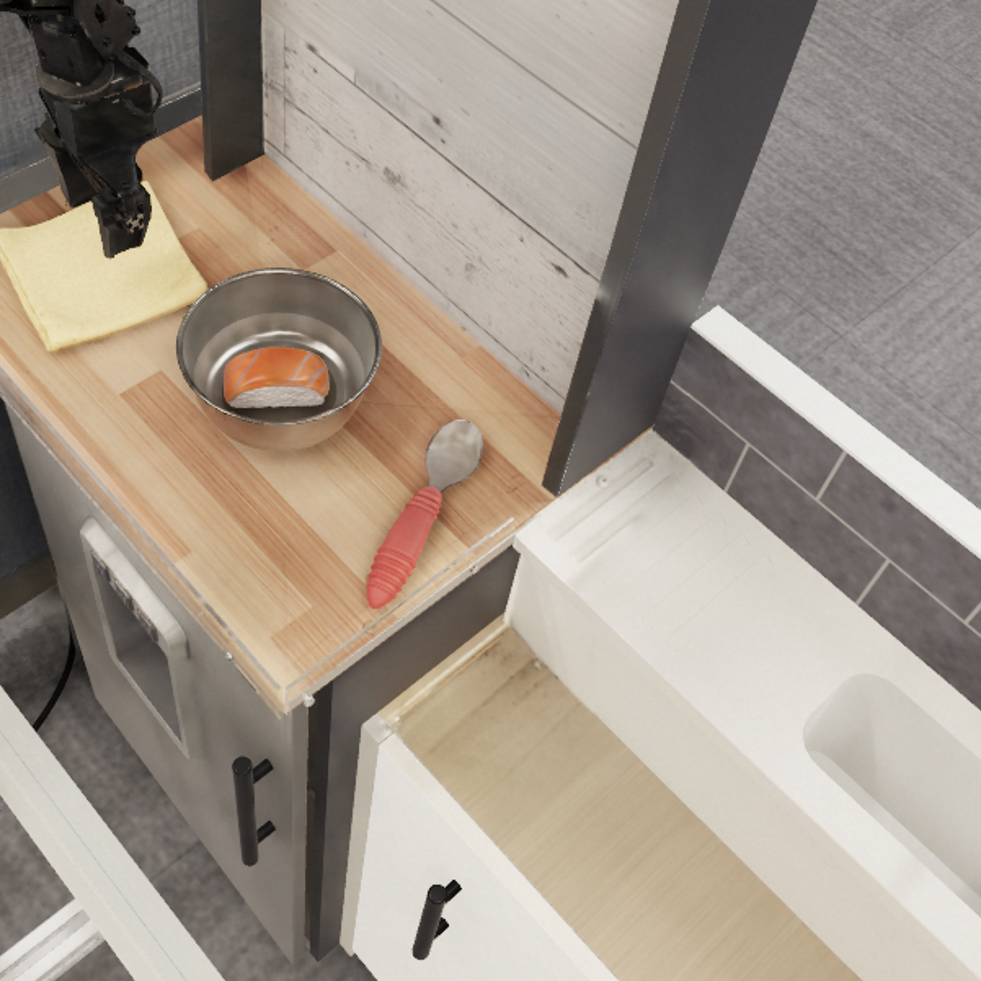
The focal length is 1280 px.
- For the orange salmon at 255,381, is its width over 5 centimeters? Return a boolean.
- False
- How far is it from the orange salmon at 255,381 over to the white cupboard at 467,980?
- 45.2 centimeters
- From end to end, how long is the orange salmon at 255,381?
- 6.1 centimeters
